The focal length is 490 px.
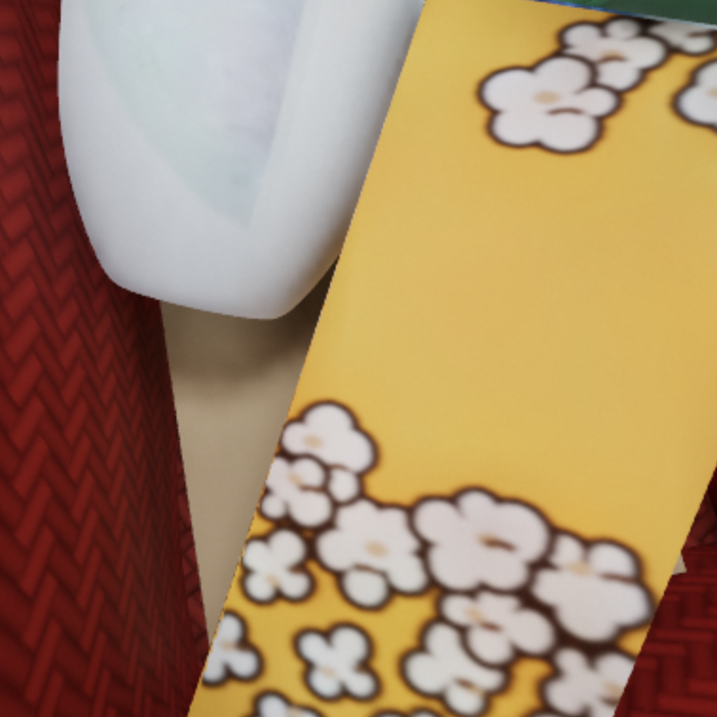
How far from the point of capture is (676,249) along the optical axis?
0.304 feet

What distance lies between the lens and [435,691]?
75 millimetres

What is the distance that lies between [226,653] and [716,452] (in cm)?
8.5

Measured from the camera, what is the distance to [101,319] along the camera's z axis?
0.141m

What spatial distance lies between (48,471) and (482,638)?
9.4 cm

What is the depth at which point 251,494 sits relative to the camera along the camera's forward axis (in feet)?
0.513

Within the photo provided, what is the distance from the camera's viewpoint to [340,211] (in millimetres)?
123

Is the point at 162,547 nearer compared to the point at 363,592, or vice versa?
the point at 363,592

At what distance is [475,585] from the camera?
79 mm

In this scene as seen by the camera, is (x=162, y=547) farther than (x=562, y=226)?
Yes

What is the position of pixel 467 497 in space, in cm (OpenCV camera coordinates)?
(1.6, 2.3, 8.2)

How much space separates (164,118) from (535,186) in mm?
74

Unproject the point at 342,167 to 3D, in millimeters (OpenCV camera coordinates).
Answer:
(-6, -44, 115)

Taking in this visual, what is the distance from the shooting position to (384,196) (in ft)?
0.321

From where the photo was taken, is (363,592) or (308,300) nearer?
(363,592)

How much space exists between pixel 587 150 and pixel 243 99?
0.219 ft

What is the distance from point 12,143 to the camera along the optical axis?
0.110m

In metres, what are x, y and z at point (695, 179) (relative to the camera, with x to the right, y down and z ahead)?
(0.057, -0.031, 0.096)

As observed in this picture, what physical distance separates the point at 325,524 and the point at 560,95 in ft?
0.304

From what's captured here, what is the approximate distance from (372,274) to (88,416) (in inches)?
3.43

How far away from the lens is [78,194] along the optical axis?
11.3 centimetres
